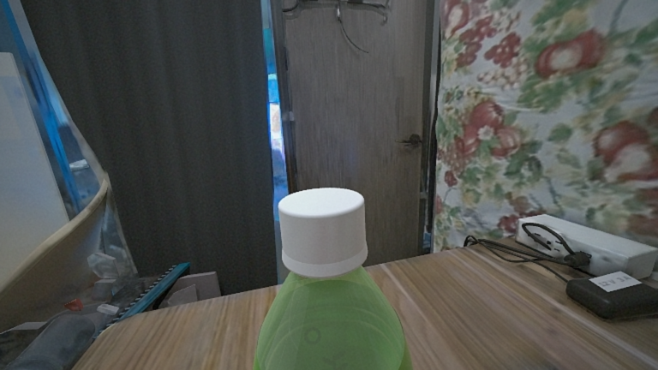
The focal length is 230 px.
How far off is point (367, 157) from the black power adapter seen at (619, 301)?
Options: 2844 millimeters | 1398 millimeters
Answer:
1398 millimeters
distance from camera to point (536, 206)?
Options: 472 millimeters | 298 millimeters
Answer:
472 millimeters
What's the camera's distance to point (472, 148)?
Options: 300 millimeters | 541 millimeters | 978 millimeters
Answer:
541 millimeters
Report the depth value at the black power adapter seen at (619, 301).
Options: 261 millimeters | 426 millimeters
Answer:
261 millimeters
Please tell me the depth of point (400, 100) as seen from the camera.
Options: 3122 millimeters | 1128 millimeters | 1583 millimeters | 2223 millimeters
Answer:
1583 millimeters
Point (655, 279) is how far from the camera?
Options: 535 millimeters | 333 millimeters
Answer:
333 millimeters
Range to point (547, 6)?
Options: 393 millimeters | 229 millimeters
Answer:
393 millimeters
